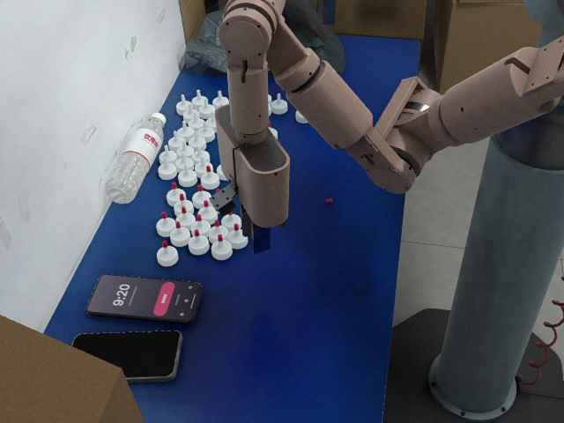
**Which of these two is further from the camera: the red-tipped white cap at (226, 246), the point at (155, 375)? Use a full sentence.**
In this photo, of the red-tipped white cap at (226, 246) and the point at (155, 375), the more distant one is the red-tipped white cap at (226, 246).

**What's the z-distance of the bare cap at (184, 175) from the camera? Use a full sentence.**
In this image, the depth of the bare cap at (184, 175) is roughly 122.7 cm.

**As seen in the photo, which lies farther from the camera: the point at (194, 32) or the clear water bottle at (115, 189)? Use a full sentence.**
Measured from the camera, the farther of the point at (194, 32) and the clear water bottle at (115, 189) is the point at (194, 32).

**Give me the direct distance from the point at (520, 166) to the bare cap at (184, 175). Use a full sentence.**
The distance of the point at (520, 166) from the bare cap at (184, 175) is about 57.6 cm.

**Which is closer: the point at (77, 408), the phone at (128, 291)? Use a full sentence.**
From the camera's viewpoint, the closer of the point at (77, 408) and the phone at (128, 291) is the point at (77, 408).

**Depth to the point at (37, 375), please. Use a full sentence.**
The image puts the point at (37, 375) at a depth of 50.4 cm.

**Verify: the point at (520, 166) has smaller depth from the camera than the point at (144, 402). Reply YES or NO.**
NO

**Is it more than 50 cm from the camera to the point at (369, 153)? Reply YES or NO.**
YES

